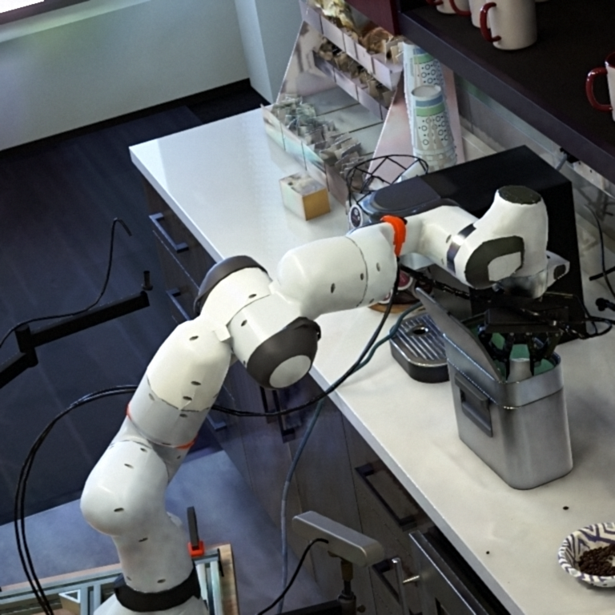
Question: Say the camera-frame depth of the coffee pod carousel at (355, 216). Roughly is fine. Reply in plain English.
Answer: The image puts the coffee pod carousel at (355, 216) at a depth of 3.8 m.

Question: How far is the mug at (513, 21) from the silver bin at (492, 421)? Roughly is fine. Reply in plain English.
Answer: The distance of the mug at (513, 21) from the silver bin at (492, 421) is about 0.7 m.

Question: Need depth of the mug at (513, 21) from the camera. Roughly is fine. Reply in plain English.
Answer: The camera sees the mug at (513, 21) at a depth of 3.2 m.

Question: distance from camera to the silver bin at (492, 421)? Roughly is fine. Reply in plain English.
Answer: The silver bin at (492, 421) appears at a camera distance of 3.2 m.

